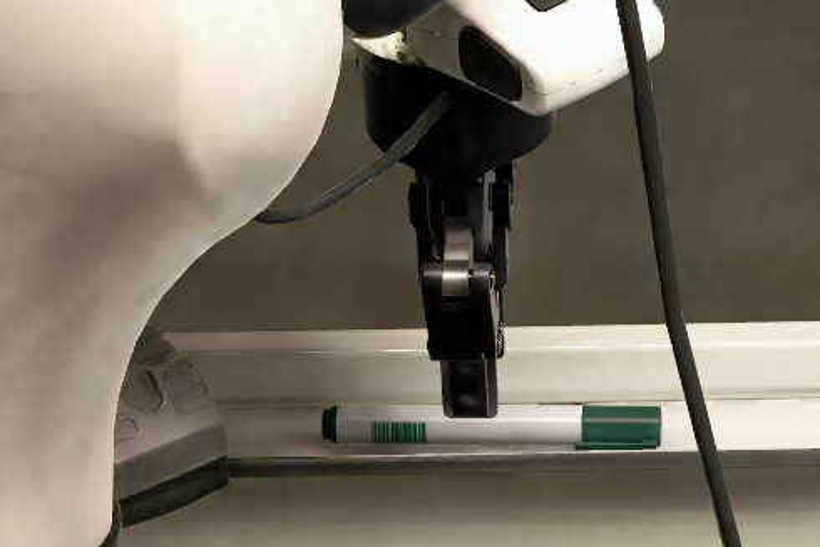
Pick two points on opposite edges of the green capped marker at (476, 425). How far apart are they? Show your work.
Actual size ≈ 11.0 cm
Opposite edges: (321, 425), (580, 425)
Apparent size = 580 - 321 = 259 px
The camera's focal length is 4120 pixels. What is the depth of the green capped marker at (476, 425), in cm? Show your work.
Depth = focal length * actual size / apparent size = 4120 * 11.0 / 259 = 175.0 cm
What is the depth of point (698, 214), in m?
2.078
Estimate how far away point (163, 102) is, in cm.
97.7
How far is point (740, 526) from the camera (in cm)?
215.1
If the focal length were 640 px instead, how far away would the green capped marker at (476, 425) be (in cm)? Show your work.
Depth = focal length * actual size / apparent size = 640 * 11.0 / 259 = 27.2 cm
